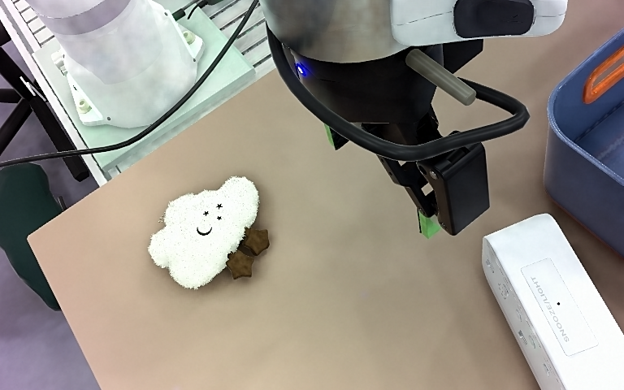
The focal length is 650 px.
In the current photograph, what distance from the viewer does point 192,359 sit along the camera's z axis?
20.02 inches

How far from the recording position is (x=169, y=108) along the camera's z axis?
0.812 m

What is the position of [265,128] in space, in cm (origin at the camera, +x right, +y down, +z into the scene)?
(-4.4, -6.2, 60.7)

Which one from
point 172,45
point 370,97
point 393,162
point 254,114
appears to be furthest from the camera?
point 172,45

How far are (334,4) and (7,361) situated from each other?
1569 millimetres

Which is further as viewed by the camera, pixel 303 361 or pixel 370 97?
pixel 303 361

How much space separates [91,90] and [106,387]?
0.397 meters

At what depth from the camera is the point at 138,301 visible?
544mm

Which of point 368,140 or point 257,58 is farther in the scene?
point 257,58

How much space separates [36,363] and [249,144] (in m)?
1.189

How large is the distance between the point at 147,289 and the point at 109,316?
0.124 ft

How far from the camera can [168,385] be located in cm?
50.2

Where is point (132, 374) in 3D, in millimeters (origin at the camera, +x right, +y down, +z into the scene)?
(-141, 141, 512)

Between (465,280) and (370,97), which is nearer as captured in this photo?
(370,97)

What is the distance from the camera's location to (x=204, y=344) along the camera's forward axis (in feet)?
1.683

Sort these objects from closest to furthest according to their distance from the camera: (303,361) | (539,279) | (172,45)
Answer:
(539,279), (303,361), (172,45)

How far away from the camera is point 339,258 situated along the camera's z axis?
52.6cm

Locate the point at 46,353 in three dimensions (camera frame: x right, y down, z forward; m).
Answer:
(-0.628, 0.374, 1.541)

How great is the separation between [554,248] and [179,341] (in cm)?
29.1

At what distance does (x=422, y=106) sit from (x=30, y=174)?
1603 millimetres

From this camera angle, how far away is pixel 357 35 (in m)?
0.257

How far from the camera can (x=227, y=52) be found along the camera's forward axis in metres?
0.852

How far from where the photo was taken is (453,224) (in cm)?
34.5
